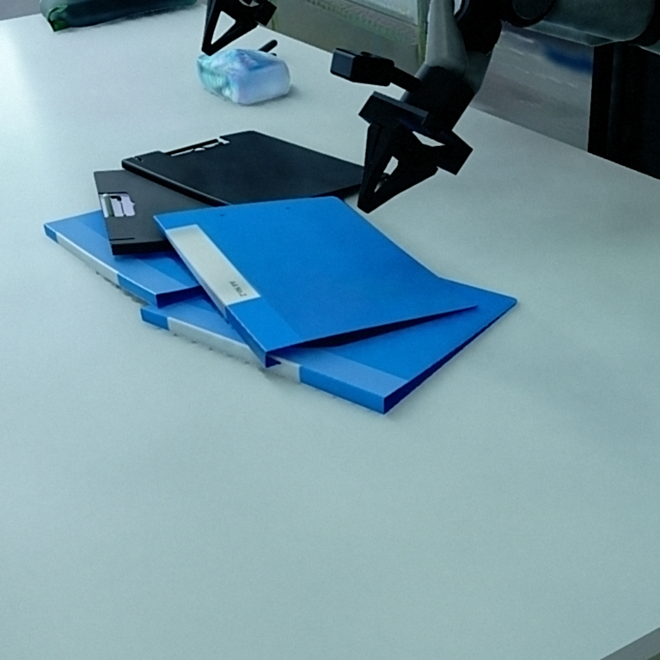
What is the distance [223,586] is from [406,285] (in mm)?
422

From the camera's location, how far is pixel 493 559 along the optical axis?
0.646 meters

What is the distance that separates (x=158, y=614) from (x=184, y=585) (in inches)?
1.11

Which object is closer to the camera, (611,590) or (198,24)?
(611,590)

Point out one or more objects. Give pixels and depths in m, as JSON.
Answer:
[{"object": "blue folder", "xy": [388, 380], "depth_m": 0.820}]

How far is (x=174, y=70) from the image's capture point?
186.6cm

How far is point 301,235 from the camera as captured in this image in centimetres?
105.4

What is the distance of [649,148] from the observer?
1.303 meters

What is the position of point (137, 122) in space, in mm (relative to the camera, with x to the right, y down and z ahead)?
(-325, -350, 1583)

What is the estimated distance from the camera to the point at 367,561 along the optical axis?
0.653m

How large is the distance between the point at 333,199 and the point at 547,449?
20.22 inches

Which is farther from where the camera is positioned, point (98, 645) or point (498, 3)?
point (498, 3)

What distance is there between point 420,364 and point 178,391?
0.728 feet

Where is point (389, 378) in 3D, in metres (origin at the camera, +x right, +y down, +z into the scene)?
(0.052, 0.043, 0.823)

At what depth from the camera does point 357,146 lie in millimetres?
1393

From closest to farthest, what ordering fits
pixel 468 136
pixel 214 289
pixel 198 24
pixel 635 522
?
pixel 635 522
pixel 214 289
pixel 468 136
pixel 198 24

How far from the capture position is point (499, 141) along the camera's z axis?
136.4 cm

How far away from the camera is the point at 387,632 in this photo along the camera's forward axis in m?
0.597
